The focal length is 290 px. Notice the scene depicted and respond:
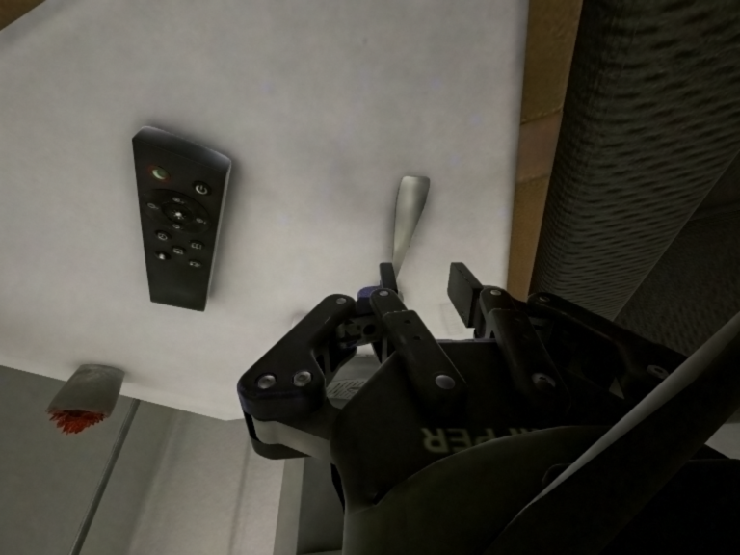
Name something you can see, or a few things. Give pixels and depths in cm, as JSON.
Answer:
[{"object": "black remote control", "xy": [184, 263], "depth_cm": 19.3}, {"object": "red-topped cup", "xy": [68, 408], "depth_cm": 33.0}, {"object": "silver spoon", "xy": [409, 198], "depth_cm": 17.0}]

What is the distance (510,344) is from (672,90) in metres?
0.231

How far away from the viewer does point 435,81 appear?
0.125m

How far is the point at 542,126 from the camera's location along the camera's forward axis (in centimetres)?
18.2

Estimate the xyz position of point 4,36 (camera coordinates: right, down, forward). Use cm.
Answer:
(-13.9, -9.2, 10.9)

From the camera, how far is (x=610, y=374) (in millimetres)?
107

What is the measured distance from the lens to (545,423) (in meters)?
0.069

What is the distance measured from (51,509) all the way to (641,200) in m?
1.181

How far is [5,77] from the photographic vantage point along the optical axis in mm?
119

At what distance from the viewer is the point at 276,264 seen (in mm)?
221

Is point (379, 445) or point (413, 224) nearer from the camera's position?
point (379, 445)

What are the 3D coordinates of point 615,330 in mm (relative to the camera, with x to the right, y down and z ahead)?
(85, 18, 99)

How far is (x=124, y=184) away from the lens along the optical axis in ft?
0.528

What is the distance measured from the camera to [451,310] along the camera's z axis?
288 mm

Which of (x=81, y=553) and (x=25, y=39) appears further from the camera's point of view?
(x=81, y=553)

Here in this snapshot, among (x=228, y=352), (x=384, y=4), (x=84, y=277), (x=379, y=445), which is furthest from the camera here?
(x=228, y=352)

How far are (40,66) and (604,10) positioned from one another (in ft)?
0.980

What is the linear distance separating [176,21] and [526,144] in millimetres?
195
